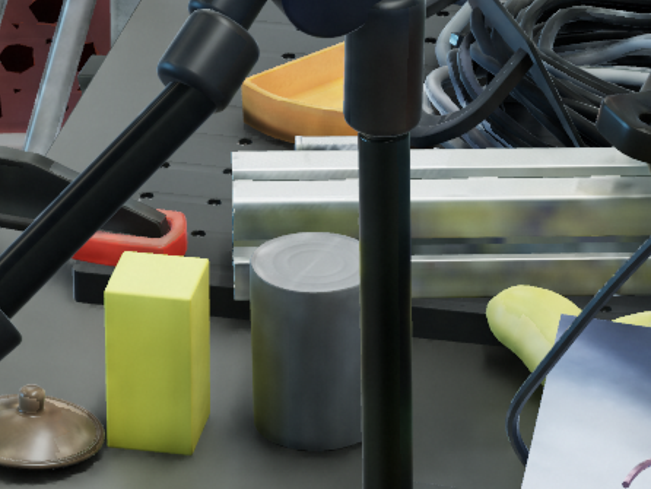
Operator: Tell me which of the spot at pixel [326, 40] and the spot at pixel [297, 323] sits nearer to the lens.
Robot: spot at pixel [297, 323]
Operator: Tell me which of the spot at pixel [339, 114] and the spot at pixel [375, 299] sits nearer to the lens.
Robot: spot at pixel [375, 299]
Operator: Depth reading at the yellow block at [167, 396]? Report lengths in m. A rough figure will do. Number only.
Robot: 1.7
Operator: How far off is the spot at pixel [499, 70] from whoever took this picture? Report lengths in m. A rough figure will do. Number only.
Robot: 1.9
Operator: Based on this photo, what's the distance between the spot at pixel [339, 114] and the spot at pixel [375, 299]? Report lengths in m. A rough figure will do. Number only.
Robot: 0.3
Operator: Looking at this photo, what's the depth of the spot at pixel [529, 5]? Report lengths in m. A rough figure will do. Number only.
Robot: 2.0
